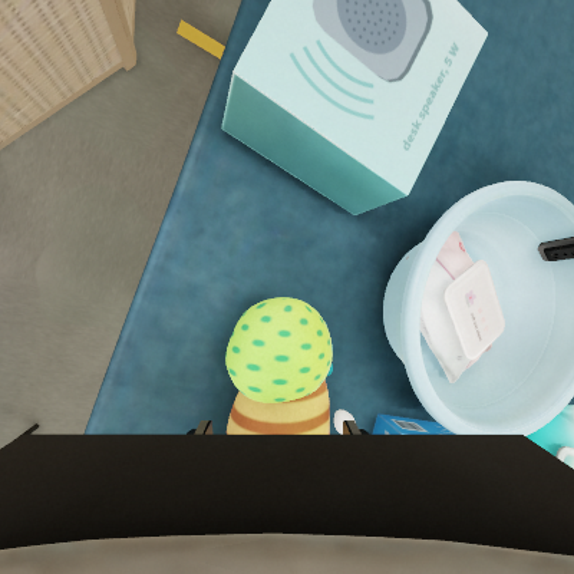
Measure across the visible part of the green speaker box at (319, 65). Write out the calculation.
Physical size: about 16.4 cm
Edge pixels: (254, 32), (441, 126)
Size in pixels = sqrt((441 - 254)^2 + (126 - 32)^2) = 209 px
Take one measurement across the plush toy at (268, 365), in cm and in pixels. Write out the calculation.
Physical size: about 9.5 cm
Edge pixels: (227, 365), (332, 365)
Size in pixels = 332 - 227 = 105 px
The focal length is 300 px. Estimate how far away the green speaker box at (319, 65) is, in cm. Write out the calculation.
Distance = focal length * physical size / size in pixels = 300 * 16.4 / 209 = 23.5 cm
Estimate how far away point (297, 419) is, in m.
0.25
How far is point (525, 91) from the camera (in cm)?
38.5
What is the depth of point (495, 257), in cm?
37.3
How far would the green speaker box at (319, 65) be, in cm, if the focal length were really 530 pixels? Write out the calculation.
Distance = focal length * physical size / size in pixels = 530 * 16.4 / 209 = 41.6 cm
